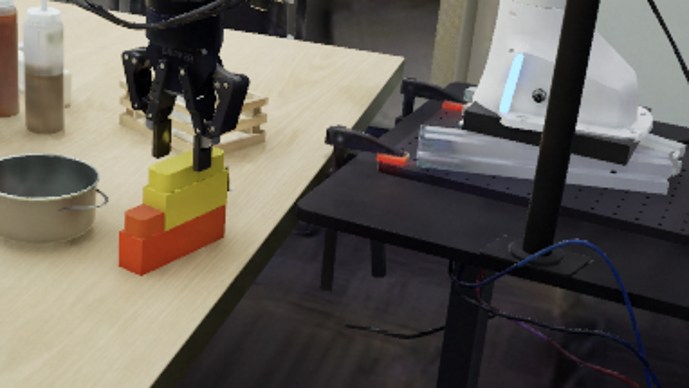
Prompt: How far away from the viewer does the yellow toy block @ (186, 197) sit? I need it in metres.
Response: Approximately 1.10 metres.

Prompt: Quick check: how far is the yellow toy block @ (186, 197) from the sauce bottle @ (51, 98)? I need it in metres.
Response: I get 0.37 metres.

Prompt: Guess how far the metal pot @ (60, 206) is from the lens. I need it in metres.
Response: The depth is 1.10 metres.

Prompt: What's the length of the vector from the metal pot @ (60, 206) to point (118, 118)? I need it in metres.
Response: About 0.40 metres apart.

